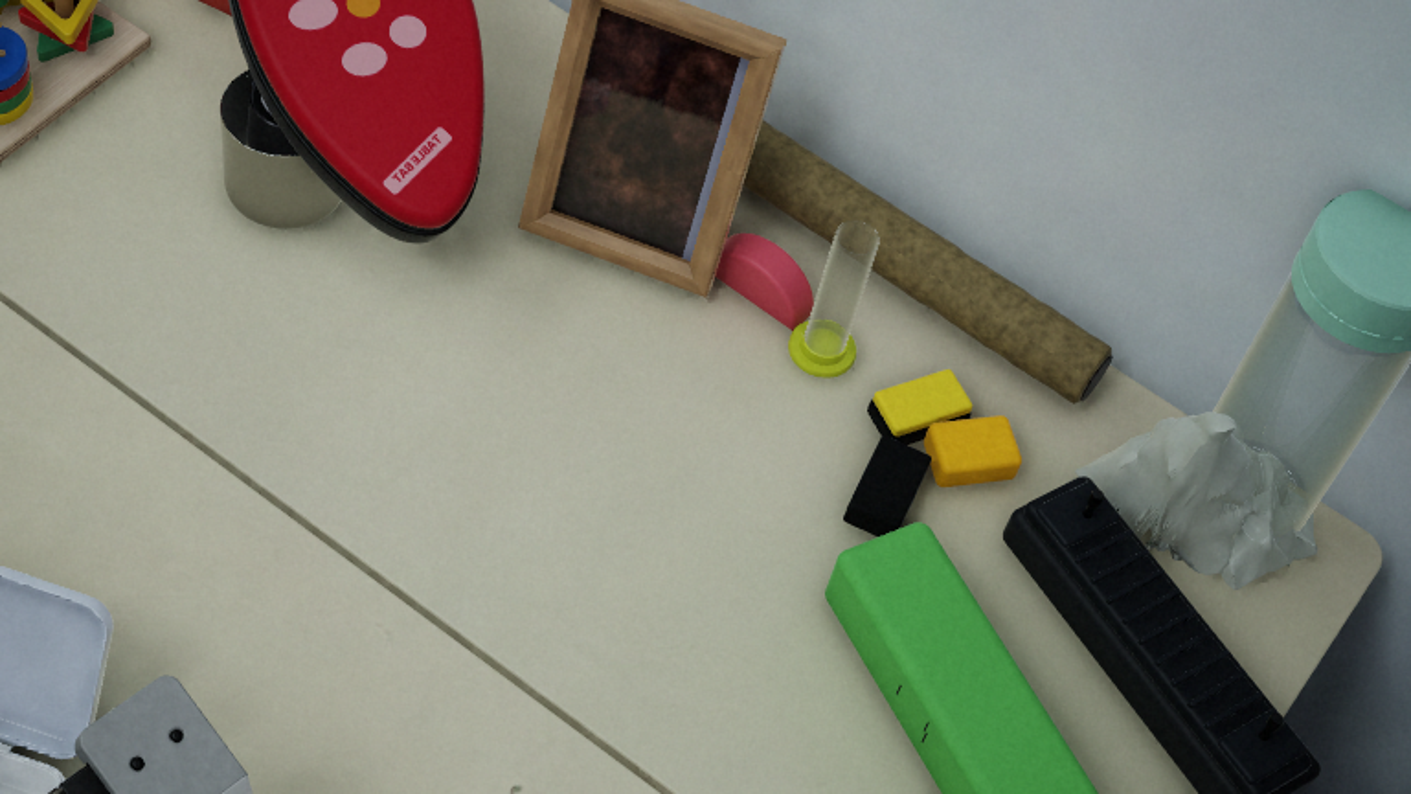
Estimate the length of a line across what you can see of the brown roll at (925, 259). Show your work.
Real size ≈ 3.9 cm
Edges: (904, 291), (941, 235)
Size in the image = √((941 - 904)² + (291 - 235)²) = 67 px
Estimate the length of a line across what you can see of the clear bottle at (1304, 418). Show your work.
Real size ≈ 7.4 cm
Edges: (1234, 372), (1352, 450)
Size in the image = √((1352 - 1234)² + (450 - 372)²) = 141 px
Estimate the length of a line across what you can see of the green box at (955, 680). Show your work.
Real size ≈ 6.7 cm
Edges: (897, 718), (1006, 649)
Size in the image = √((1006 - 897)² + (718 - 649)²) = 129 px
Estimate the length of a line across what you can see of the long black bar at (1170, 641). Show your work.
Real size ≈ 5.8 cm
Edges: (1115, 686), (1201, 617)
Size in the image = √((1201 - 1115)² + (686 - 617)²) = 110 px
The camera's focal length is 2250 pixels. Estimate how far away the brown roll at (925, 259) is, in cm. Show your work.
Depth = focal length · real size / size in the image = 2250 · 3.9 / 67 = 131.0 cm
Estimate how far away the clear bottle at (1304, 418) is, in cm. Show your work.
Depth = focal length · real size / size in the image = 2250 · 7.4 / 141 = 118.1 cm
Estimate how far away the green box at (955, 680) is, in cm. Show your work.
Depth = focal length · real size / size in the image = 2250 · 6.7 / 129 = 116.9 cm
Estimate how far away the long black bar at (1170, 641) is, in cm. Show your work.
Depth = focal length · real size / size in the image = 2250 · 5.8 / 110 = 118.6 cm
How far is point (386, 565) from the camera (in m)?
1.180
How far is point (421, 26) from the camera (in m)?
1.231
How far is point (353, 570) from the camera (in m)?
1.175
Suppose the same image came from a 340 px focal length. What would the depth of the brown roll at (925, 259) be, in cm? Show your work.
Depth = focal length · real size / size in the image = 340 · 3.9 / 67 = 19.8 cm
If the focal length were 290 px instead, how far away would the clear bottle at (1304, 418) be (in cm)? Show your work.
Depth = focal length · real size / size in the image = 290 · 7.4 / 141 = 15.2 cm
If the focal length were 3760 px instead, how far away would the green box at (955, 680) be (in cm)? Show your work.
Depth = focal length · real size / size in the image = 3760 · 6.7 / 129 = 195.3 cm
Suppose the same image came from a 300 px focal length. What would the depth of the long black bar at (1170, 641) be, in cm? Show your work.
Depth = focal length · real size / size in the image = 300 · 5.8 / 110 = 15.8 cm
